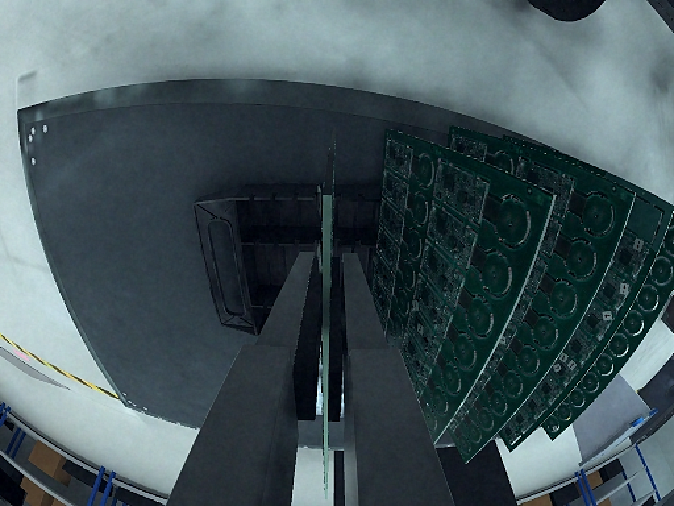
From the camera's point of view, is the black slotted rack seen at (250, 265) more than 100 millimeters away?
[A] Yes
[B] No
A
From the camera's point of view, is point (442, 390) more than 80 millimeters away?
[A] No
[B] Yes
B
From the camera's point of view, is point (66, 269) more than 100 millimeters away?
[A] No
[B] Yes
B
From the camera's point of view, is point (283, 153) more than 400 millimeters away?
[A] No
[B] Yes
A
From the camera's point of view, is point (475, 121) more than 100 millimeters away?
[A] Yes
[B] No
A
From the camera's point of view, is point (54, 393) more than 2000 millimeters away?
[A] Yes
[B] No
B
